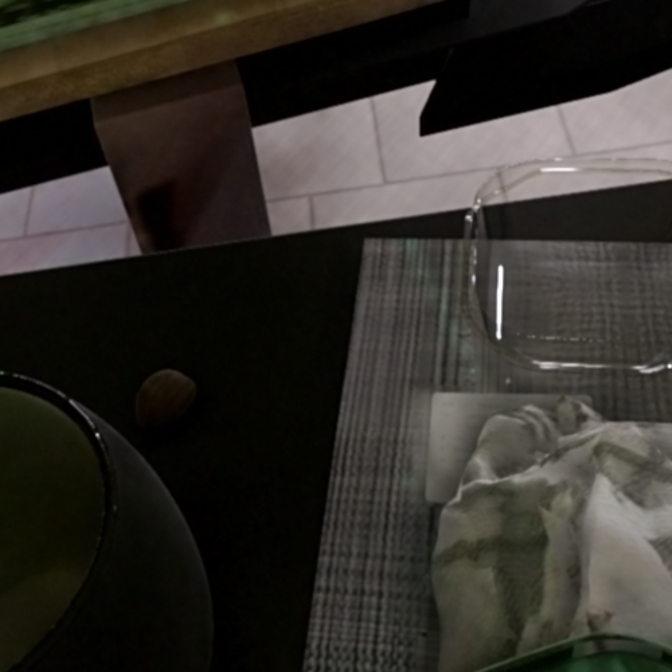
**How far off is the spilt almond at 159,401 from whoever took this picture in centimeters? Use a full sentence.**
The estimated depth of the spilt almond at 159,401 from the camera is 32.3 cm.

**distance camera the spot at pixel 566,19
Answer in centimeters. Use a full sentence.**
The camera is separated from the spot at pixel 566,19 by 70.2 cm.

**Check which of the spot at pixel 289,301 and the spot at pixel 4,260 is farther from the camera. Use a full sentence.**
Out of the spot at pixel 289,301 and the spot at pixel 4,260, the one further from the camera is the spot at pixel 4,260.

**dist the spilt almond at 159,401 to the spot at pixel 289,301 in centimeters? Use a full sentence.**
The segment joining the spilt almond at 159,401 and the spot at pixel 289,301 has a length of 7.0 cm.

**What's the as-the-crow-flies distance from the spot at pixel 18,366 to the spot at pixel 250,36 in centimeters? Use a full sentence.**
The straight-line distance between the spot at pixel 18,366 and the spot at pixel 250,36 is 26.0 cm.

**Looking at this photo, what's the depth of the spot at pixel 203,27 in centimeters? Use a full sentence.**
In this image, the depth of the spot at pixel 203,27 is roughly 51.5 cm.

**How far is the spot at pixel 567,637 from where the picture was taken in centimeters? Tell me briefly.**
The spot at pixel 567,637 sits 22.0 cm from the camera.

